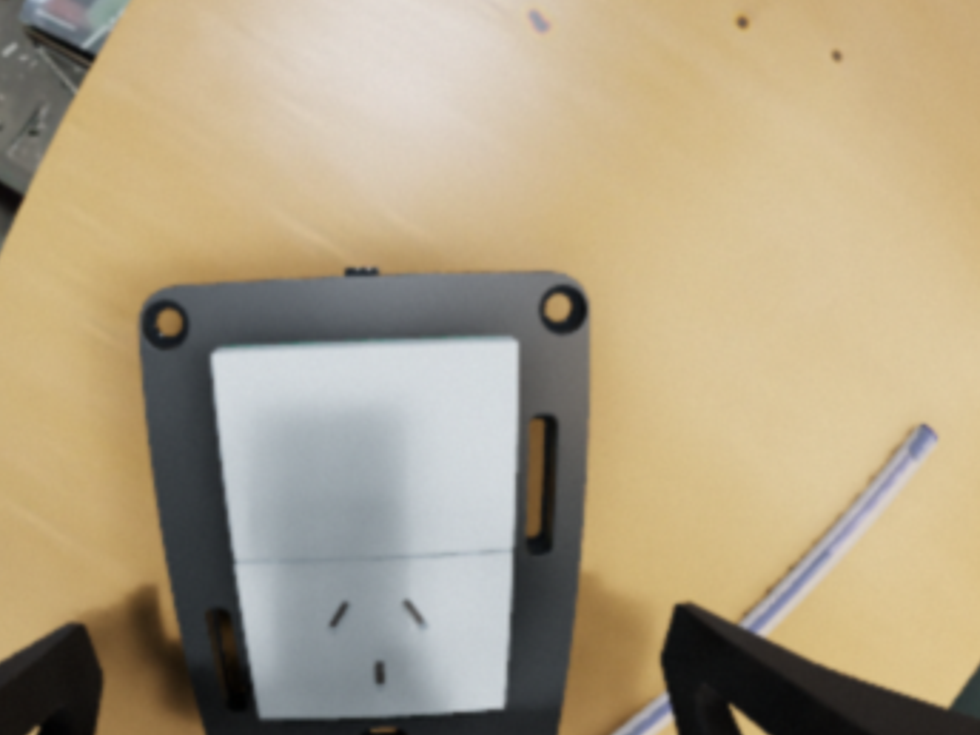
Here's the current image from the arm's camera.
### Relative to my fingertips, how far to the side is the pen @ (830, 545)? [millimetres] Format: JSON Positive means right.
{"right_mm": 120}

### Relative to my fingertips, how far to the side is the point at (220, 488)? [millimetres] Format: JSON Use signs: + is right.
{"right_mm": -29}

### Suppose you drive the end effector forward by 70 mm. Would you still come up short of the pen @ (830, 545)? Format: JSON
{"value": false}

